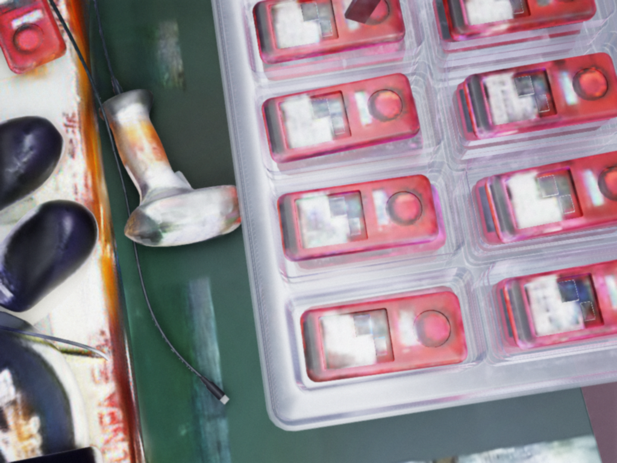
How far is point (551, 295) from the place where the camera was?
614 millimetres

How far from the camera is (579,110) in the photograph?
0.642 metres

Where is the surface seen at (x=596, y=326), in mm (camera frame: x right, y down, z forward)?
(201, 66, 608)

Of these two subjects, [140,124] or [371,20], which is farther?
[140,124]

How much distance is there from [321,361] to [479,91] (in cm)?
23.2

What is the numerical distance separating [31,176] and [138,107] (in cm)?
10.5

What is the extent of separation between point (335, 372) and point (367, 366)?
23 millimetres

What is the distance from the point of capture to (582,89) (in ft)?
2.121

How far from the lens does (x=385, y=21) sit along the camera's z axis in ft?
2.183

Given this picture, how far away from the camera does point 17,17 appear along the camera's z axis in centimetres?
74.2

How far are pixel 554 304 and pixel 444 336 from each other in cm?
8.1

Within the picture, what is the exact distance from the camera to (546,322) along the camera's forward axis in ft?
2.001

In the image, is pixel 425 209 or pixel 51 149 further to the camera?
pixel 51 149

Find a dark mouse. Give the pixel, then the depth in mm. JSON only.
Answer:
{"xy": [41, 266], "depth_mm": 673}

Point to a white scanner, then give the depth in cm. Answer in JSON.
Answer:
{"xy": [170, 196], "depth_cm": 68.5}

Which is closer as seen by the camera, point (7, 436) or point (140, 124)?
point (7, 436)

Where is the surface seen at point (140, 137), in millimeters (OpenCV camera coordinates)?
(-137, -77, 713)

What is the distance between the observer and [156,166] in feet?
2.303

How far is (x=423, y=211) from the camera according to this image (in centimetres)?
62.8
